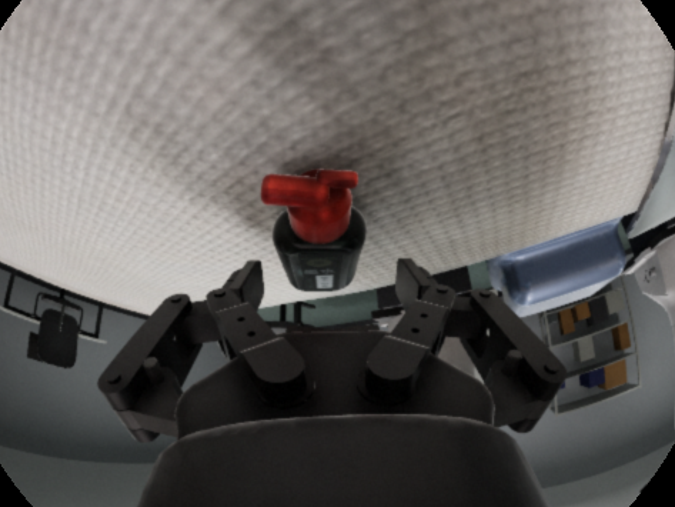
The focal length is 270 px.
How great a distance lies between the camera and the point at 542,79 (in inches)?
2.69

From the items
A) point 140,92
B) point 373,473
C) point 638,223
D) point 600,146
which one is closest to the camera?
point 373,473

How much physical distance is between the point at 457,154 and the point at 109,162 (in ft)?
0.56

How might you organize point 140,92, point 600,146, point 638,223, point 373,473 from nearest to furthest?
point 373,473, point 140,92, point 600,146, point 638,223

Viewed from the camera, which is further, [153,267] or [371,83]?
[153,267]

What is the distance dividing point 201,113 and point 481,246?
0.671 feet

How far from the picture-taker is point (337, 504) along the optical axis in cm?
1.7

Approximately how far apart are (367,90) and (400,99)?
0.01 metres

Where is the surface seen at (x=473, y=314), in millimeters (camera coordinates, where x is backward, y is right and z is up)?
(-101, 56, -25)

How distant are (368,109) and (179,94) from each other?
0.07 metres

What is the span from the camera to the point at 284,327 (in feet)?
6.60

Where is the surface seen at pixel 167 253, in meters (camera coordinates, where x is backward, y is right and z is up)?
(-0.194, -0.139, -0.001)

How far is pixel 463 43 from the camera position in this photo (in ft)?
0.21

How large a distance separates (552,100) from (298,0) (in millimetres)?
104

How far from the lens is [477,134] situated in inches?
3.91

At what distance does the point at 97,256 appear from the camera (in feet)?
0.64

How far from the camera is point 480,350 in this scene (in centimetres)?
9.7

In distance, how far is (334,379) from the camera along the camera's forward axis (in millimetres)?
65

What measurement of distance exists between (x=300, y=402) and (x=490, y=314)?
0.07 meters

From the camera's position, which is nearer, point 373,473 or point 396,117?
point 373,473

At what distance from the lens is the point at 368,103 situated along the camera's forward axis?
8.8 cm

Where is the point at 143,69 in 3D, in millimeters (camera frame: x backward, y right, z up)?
(-61, -66, 63)

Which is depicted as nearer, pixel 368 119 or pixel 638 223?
pixel 368 119
